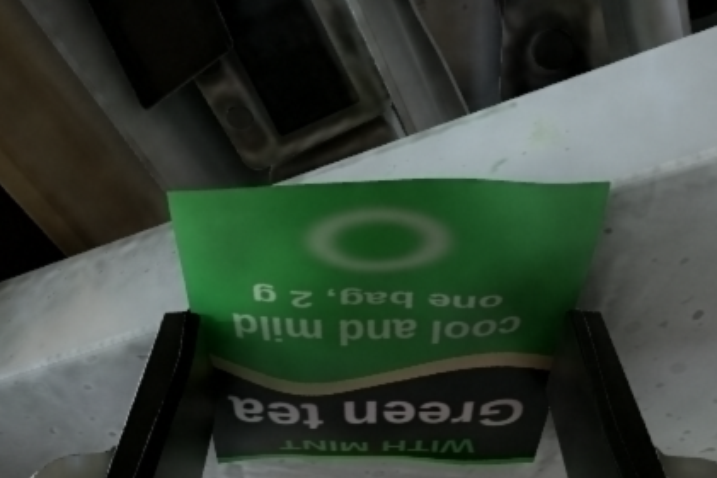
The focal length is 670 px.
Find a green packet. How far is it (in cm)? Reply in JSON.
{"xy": [275, 293], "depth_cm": 10.8}
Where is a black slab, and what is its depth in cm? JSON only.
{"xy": [162, 39], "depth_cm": 22.3}
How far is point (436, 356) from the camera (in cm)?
11.7
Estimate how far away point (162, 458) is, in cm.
9.3
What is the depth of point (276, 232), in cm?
10.1
